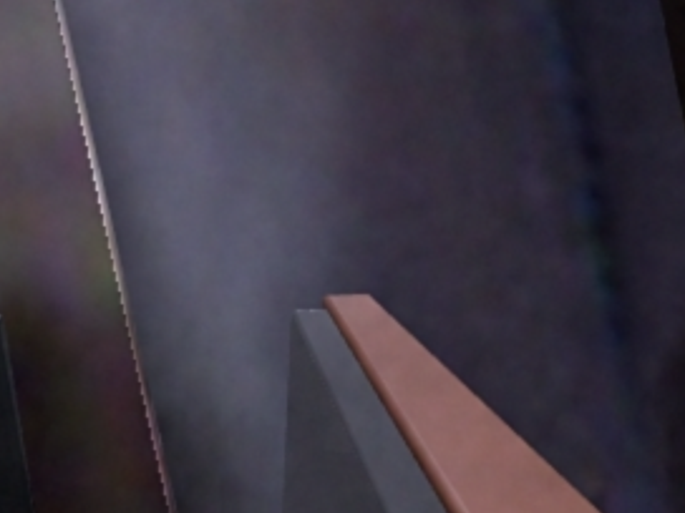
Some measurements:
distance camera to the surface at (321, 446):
0.049 m.
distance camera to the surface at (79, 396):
0.071 m.
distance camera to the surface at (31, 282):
0.072 m.
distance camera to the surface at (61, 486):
0.067 m.
